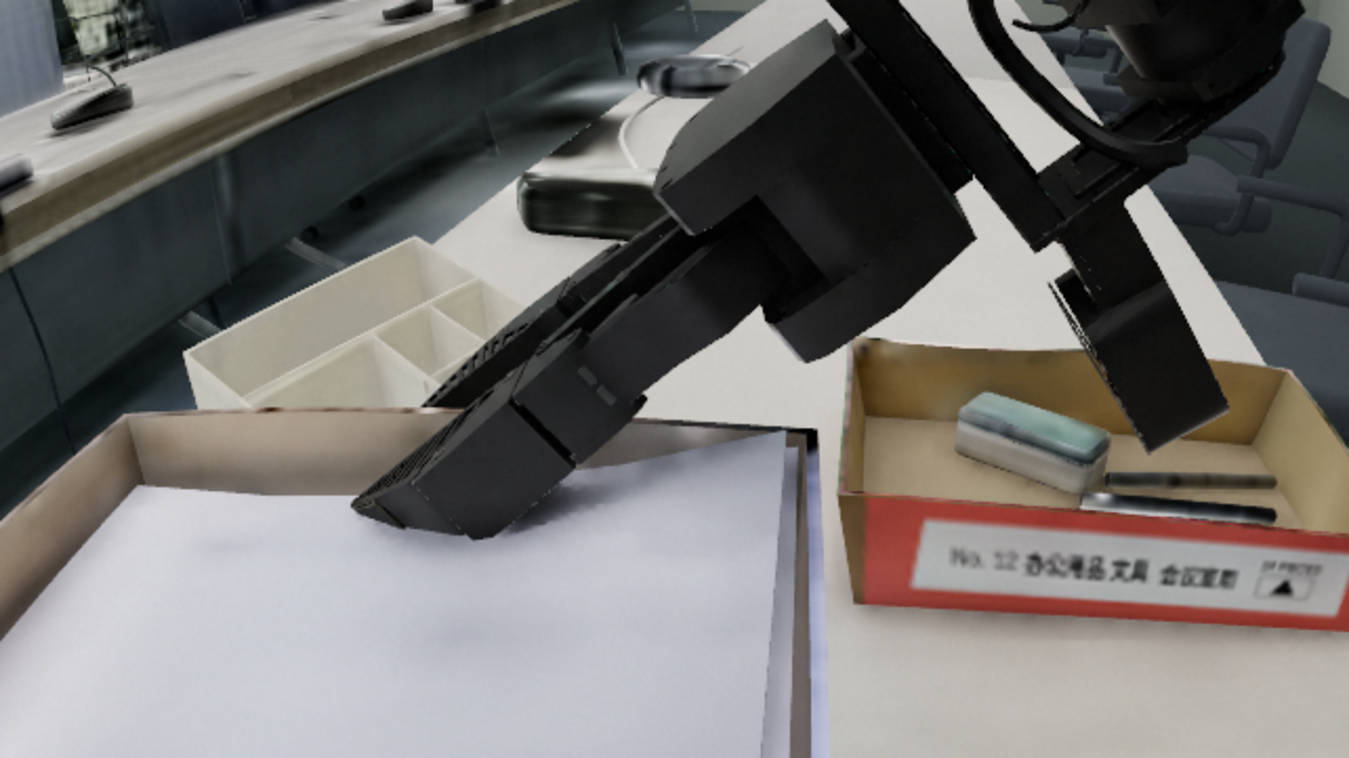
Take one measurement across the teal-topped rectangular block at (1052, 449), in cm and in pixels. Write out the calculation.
Real size ≈ 10.5 cm
Opposite edges: (958, 418), (1105, 467)
Apparent size = √((1105 − 958)² + (467 − 418)²) = 155 px
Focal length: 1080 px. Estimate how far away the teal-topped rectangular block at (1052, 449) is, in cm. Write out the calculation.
Distance from the camera = focal length × real size / apparent size = 1080 × 10.5 / 155 = 73.2 cm
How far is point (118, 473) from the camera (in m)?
0.313
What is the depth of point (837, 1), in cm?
22.8
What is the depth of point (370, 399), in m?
0.681
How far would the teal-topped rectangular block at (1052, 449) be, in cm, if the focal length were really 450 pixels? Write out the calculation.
Distance from the camera = focal length × real size / apparent size = 450 × 10.5 / 155 = 30.5 cm
